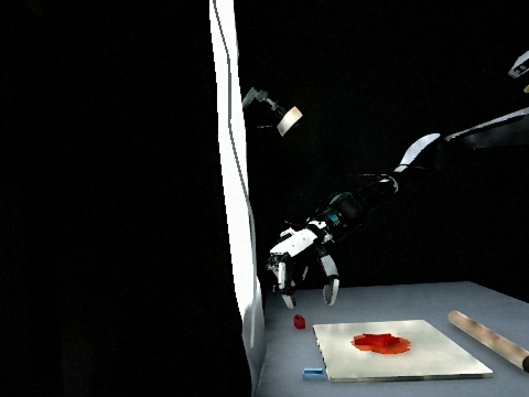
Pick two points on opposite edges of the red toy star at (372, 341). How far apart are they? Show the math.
Real size ≈ 7.4 cm
Edge pixels: (355, 342), (399, 340)
Apparent size = √((399 − 355)² + (342 − 340)²) = 44 px
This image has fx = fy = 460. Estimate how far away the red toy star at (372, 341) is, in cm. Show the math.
Depth = focal length × real size / apparent size = 460 × 7.4 / 44 = 77.4 cm
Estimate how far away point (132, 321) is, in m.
1.22
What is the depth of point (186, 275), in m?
0.82
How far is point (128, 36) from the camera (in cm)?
90.3
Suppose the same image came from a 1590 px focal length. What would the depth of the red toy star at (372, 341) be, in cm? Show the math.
Depth = focal length × real size / apparent size = 1590 × 7.4 / 44 = 267.4 cm
